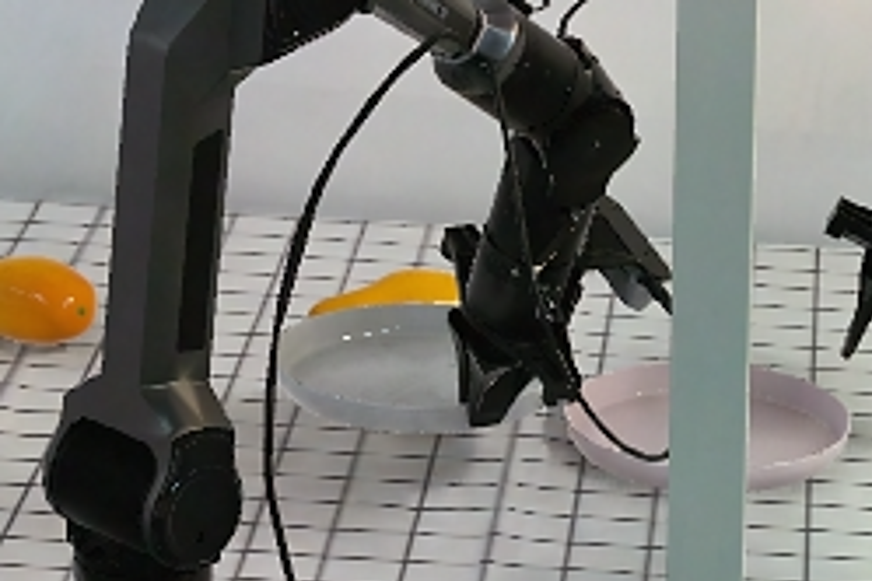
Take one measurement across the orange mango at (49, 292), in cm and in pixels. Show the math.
Physical size ≈ 5.6 cm
Edge pixels: (49, 259), (49, 342)
Size in the image = 342 − 259 = 83 px
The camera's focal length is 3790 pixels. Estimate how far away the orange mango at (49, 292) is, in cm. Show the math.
Distance from the camera = focal length × physical size / size in the image = 3790 × 5.6 / 83 = 255.7 cm
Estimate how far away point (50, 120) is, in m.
2.76
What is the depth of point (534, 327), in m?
2.22
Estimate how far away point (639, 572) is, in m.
2.26
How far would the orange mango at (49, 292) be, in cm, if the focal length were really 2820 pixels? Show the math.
Distance from the camera = focal length × physical size / size in the image = 2820 × 5.6 / 83 = 190.3 cm
